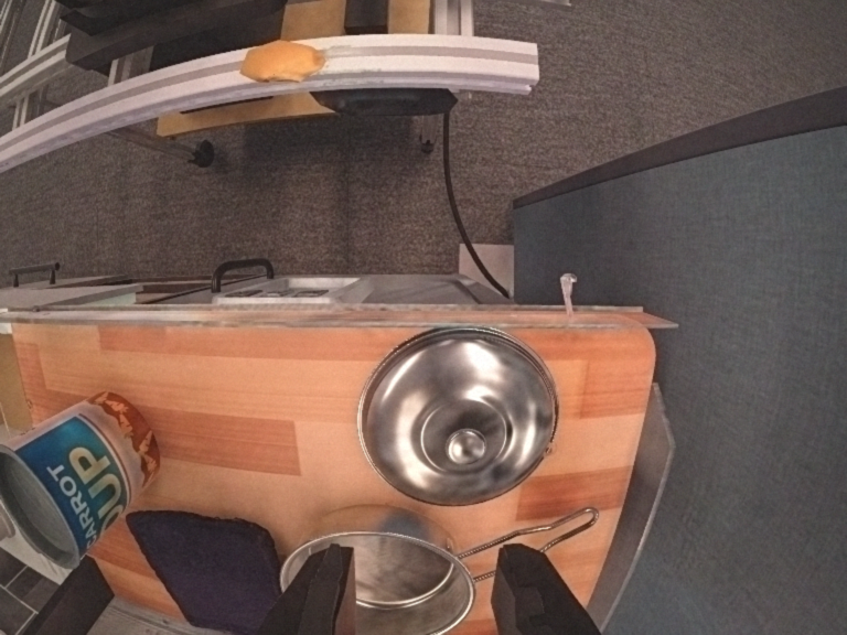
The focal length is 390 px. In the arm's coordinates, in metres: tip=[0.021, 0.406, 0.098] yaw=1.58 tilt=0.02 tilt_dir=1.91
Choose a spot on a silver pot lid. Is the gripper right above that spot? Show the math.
Silver pot lid: at (470, 441)
Spot straight below the gripper: (421, 454)
Gap right in the picture ≈ 0.019 m
Gap up in the picture ≈ 0.012 m
Picture right, in the arm's axes = (cos(yaw), sin(yaw)) = (cos(1.58), sin(1.58)) = (-0.009, 1.000)
Picture up, in the arm's axes = (-sin(yaw), cos(yaw)) = (-1.000, -0.009)
Move = gap right × picture right + gap up × picture up = 0.019 × (-0.009, 1.000) + 0.012 × (-1.000, -0.009) = (-0.012, 0.019) m
Goal = tip + move = (0.021, 0.406) + (-0.012, 0.019) = (0.009, 0.425) m
Distance to move = √((-0.012)² + 0.019²) = 0.022 m
Lined up (within 0.02 m)? 0.022 ≥ 0.02, so no
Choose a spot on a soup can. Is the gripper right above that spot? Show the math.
Soup can: at (116, 459)
Spot straight below the gripper: (421, 454)
Gap right in the picture ≈ -0.143 m
Gap up in the picture ≈ -0.005 m
Picture right, in the arm's axes = (cos(yaw), sin(yaw)) = (cos(1.58), sin(1.58)) = (-0.009, 1.000)
Picture up, in the arm's axes = (-sin(yaw), cos(yaw)) = (-1.000, -0.009)
Move = gap right × picture right + gap up × picture up = -0.143 × (-0.009, 1.000) + (-0.005) × (-1.000, -0.009) = (0.006, -0.143) m
Goal = tip + move = (0.021, 0.406) + (0.006, -0.143) = (0.027, 0.263) m
Distance to move = √(0.006² + (-0.143)²) = 0.143 m
Lined up (within 0.02 m)? 0.143 ≥ 0.02, so no
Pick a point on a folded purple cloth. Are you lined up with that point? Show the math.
Folded purple cloth: at (192, 551)
Spot straight below the gripper: (421, 454)
Gap right in the picture ≈ -0.134 m
Gap up in the picture ≈ -0.081 m
Picture right, in the arm's axes = (cos(yaw), sin(yaw)) = (cos(1.58), sin(1.58)) = (-0.009, 1.000)
Picture up, in the arm's axes = (-sin(yaw), cos(yaw)) = (-1.000, -0.009)
Move = gap right × picture right + gap up × picture up = -0.134 × (-0.009, 1.000) + (-0.081) × (-1.000, -0.009) = (0.082, -0.133) m
Goal = tip + move = (0.021, 0.406) + (0.082, -0.133) = (0.103, 0.273) m
Distance to move = √(0.082² + (-0.133)²) = 0.156 m
Lined up (within 0.02 m)? 0.156 ≥ 0.02, so no
